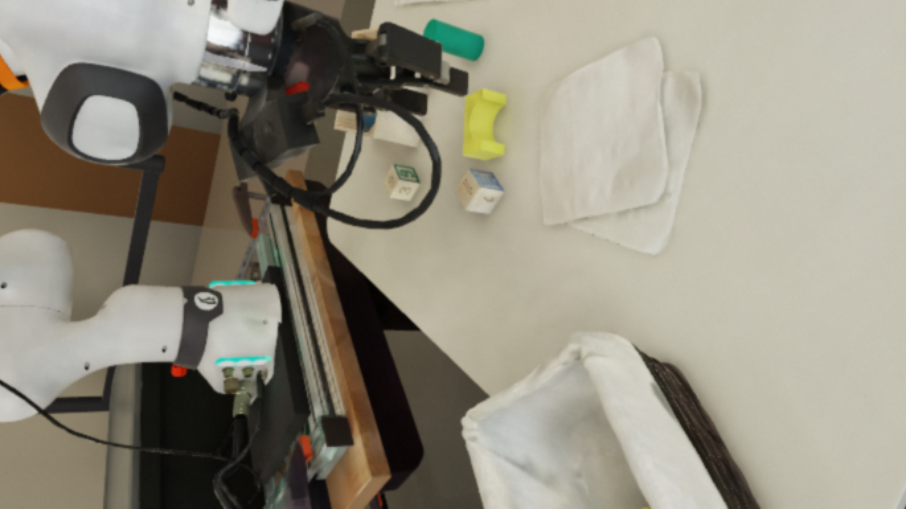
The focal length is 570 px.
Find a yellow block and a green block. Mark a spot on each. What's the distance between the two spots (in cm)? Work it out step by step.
Yellow block: at (480, 109), depth ≈ 55.4 cm
Green block: at (450, 35), depth ≈ 57.7 cm
Offset in the image plane ≈ 8.5 cm
Depth offset = 57.7 − 55.4 = 2.3 cm
Distance = √(offset in the image plane² + depth offset²) = √(8.5² + 2.3²) = 8.8 cm
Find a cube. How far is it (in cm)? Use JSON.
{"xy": [405, 181], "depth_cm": 67.0}
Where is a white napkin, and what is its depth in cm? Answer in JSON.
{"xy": [677, 109], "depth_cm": 38.8}
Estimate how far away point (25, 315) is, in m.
0.71
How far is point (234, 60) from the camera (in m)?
0.41
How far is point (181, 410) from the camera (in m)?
0.99
